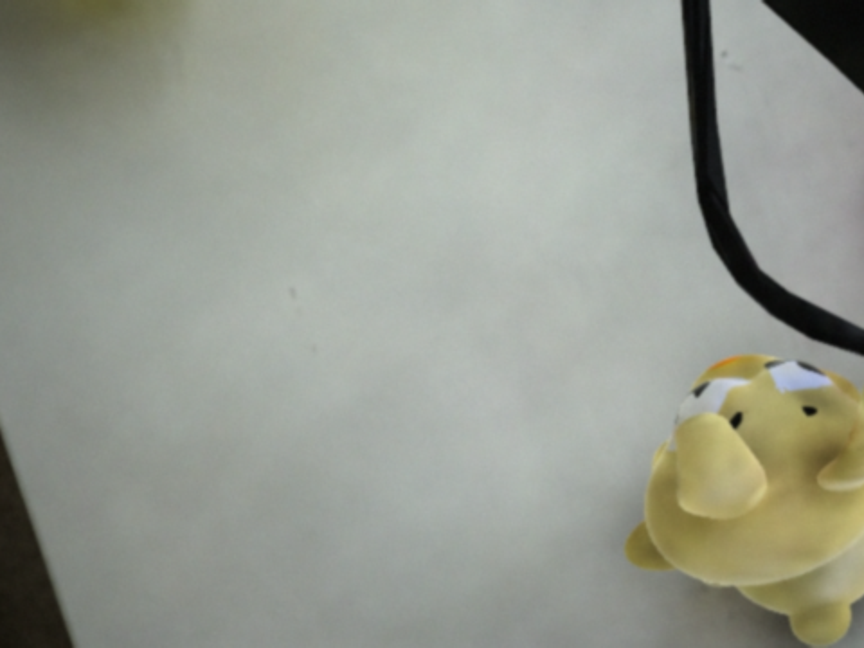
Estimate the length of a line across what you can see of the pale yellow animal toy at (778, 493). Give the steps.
Actual span ≈ 5.6 cm
Edges: (736, 588), (834, 372)
Apparent span = sqrt((834 - 736)^2 + (588 - 372)^2) = 237 px
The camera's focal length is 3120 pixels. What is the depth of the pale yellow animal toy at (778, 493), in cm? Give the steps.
Depth = focal length * actual span / apparent span = 3120 * 5.6 / 237 = 73.7 cm
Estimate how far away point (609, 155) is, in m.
0.817
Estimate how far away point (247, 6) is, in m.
0.831
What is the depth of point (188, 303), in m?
0.817
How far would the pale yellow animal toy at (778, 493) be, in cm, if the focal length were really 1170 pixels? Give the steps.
Depth = focal length * actual span / apparent span = 1170 * 5.6 / 237 = 27.6 cm
